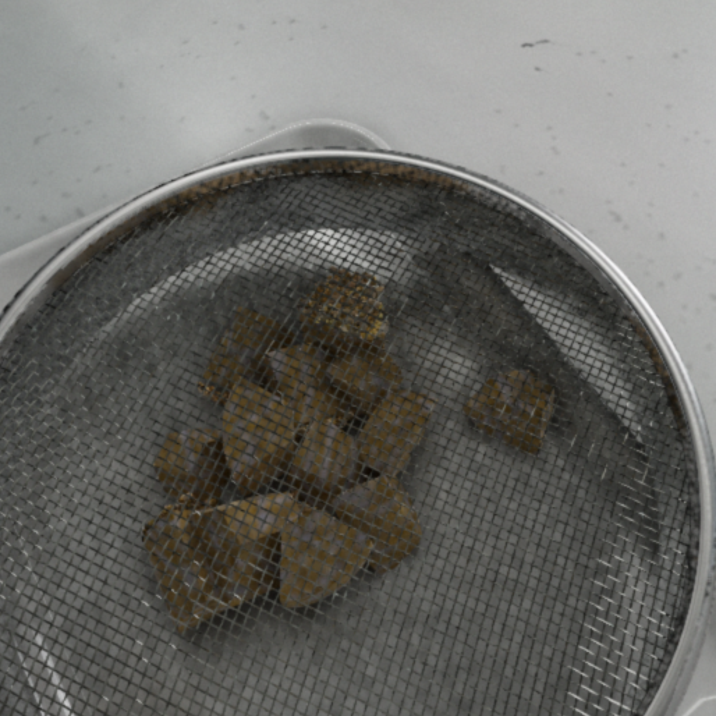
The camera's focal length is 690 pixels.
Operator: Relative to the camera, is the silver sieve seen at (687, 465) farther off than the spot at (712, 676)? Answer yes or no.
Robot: No.
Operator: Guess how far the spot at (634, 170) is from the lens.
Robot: 282 millimetres.
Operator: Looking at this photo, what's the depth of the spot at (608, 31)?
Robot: 318 millimetres.
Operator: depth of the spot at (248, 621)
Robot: 206 millimetres.
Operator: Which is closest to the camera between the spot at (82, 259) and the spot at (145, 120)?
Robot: The spot at (82, 259).
